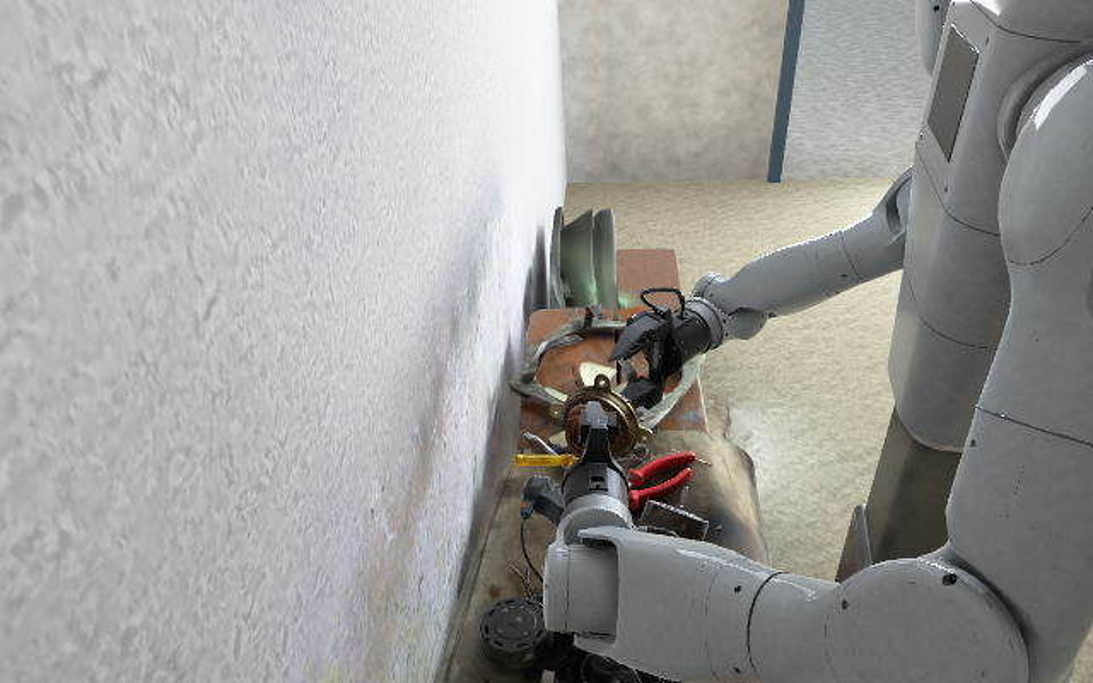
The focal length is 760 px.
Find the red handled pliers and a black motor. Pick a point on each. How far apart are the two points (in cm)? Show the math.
Red handled pliers: pixel (660, 492), depth ≈ 115.0 cm
Black motor: pixel (506, 629), depth ≈ 95.3 cm
Offset in the image plane ≈ 26.0 cm
Depth offset = 115.0 - 95.3 = 19.7 cm
Total distance = √(offset in the image plane² + depth offset²) = √(26.0² + 19.7²) = 32.6 cm
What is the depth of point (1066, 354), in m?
0.397
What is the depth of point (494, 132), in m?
1.397
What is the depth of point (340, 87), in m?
0.633
